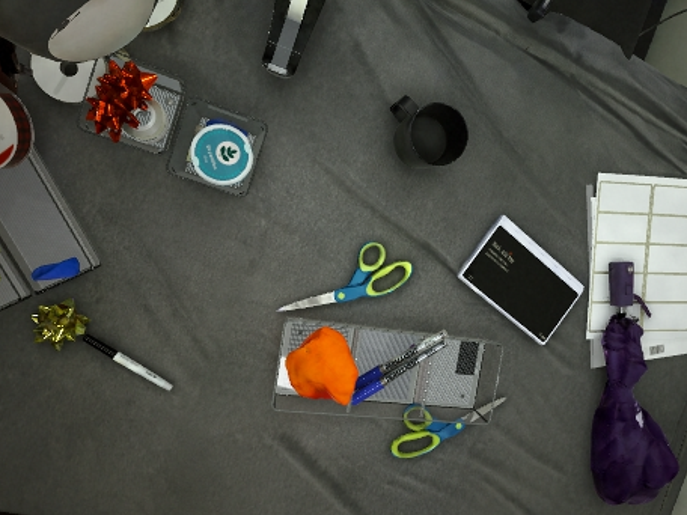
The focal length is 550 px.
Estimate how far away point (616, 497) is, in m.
0.91
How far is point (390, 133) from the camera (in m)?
0.81
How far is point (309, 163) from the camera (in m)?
0.79
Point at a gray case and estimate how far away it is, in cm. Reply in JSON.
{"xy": [26, 195], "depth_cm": 69.2}
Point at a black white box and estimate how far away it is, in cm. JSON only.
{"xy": [523, 297], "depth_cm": 87.8}
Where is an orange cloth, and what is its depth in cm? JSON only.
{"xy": [323, 378], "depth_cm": 76.0}
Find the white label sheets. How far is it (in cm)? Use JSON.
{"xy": [636, 213], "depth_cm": 93.0}
